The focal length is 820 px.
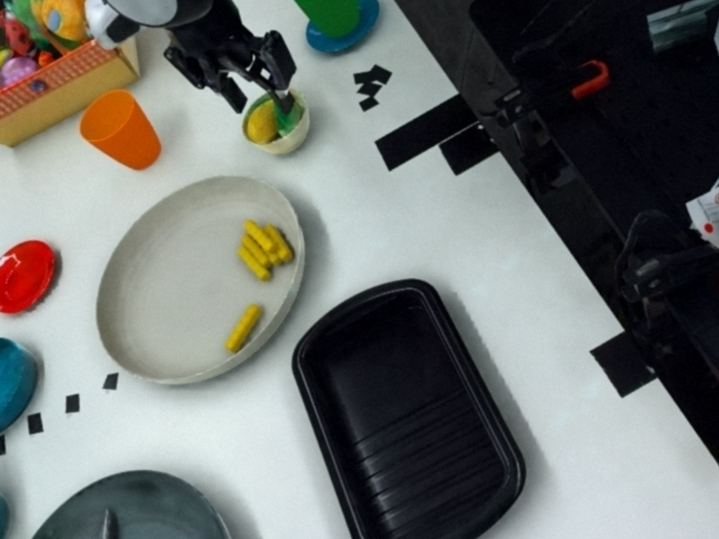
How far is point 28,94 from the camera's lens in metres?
1.09

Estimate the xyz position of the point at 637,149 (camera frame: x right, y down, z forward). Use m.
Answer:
(0.242, -0.104, 0.713)

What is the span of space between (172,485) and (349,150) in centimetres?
40.5

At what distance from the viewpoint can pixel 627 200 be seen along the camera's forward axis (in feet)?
2.32

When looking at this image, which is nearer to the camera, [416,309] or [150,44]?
[416,309]

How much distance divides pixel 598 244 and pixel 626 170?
91.3 centimetres

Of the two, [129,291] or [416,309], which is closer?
[416,309]

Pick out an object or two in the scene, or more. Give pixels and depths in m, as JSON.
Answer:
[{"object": "black tray", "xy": [420, 409], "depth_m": 0.720}]

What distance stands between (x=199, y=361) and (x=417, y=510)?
0.29 m

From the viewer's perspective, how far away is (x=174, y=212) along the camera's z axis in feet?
3.11

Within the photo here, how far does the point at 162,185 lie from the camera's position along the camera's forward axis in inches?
39.65

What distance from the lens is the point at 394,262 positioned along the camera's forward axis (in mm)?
815

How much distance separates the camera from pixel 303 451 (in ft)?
2.45

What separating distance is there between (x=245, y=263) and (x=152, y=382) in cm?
16.1

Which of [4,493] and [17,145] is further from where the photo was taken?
[17,145]

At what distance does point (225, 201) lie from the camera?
0.94m

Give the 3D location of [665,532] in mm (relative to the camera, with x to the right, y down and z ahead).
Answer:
(226, 194, 598)

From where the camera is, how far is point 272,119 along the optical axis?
912 millimetres
